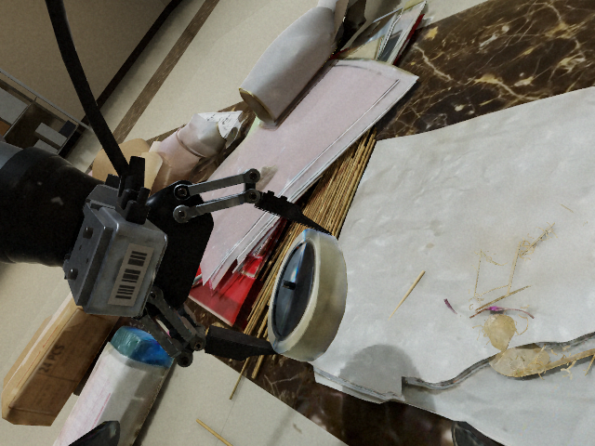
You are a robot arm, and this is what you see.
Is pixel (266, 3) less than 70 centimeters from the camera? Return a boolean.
false
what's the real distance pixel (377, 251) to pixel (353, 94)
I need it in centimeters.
30.3
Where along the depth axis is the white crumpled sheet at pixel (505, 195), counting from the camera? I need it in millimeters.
331
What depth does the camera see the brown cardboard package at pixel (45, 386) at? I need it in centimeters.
53.7
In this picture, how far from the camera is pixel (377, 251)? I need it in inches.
15.6
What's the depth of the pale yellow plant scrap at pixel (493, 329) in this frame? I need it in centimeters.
27.6
